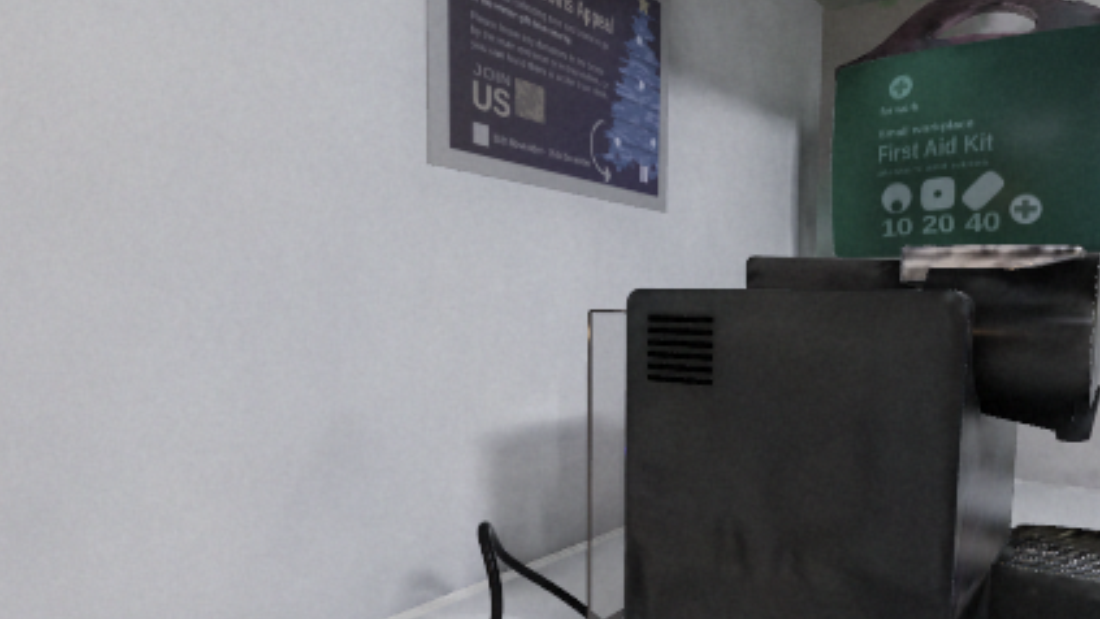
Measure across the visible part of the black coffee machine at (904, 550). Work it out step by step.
Actual size ≈ 30.8 cm
Edge pixels: (588, 550), (1086, 550)
Size in the image = 1086 - 588 = 498 px
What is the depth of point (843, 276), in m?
0.422
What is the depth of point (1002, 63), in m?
0.890
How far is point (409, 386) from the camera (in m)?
0.551
